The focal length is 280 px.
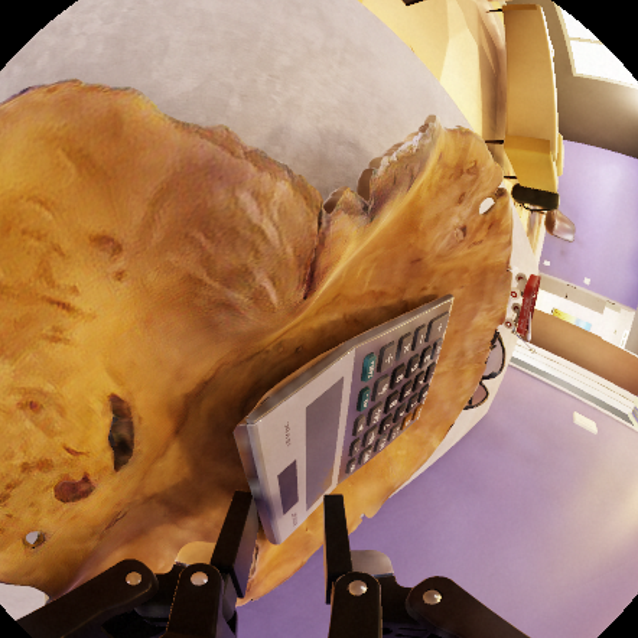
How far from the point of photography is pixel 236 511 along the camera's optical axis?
0.251 ft

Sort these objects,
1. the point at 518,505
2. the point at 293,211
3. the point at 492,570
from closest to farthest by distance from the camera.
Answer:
the point at 293,211 < the point at 492,570 < the point at 518,505

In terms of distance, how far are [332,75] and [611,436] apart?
4.726ft

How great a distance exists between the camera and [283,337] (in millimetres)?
108

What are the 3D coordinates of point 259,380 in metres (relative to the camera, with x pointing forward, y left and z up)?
(0.111, 0.024, -0.025)

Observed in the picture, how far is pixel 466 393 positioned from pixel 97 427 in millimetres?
243

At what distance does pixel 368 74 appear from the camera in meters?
0.10

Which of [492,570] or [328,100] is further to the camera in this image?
[492,570]

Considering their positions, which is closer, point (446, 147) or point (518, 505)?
point (446, 147)

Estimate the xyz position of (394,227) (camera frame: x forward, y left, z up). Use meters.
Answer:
(0.107, -0.030, 0.037)

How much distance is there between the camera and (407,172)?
6.8 centimetres

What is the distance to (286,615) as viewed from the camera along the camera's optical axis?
6.73 inches

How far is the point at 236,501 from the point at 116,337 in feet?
0.22

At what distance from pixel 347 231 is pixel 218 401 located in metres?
0.07

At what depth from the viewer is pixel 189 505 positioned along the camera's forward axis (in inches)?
3.71

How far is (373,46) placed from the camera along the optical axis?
0.319 ft

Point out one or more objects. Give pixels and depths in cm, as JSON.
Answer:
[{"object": "grey calculator", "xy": [363, 407], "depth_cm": 12.2}]

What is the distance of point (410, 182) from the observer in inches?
2.87
